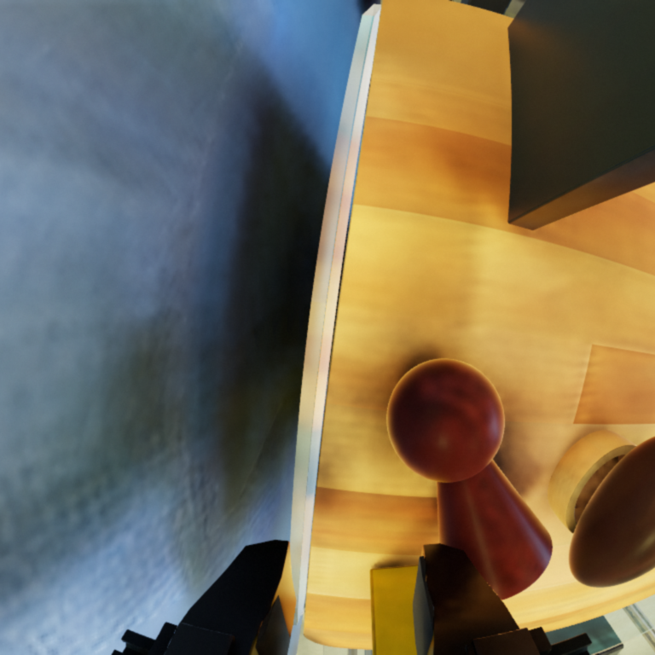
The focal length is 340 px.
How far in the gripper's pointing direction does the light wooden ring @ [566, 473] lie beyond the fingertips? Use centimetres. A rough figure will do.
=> 2 centimetres.
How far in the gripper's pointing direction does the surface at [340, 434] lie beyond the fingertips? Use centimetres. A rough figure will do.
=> 3 centimetres.
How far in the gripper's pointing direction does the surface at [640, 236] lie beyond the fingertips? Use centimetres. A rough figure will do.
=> 3 centimetres.
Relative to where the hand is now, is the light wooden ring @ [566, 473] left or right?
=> Right.
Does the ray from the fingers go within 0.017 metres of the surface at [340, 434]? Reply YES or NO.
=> NO.
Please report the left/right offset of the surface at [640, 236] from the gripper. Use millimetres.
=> Right 107 millimetres.
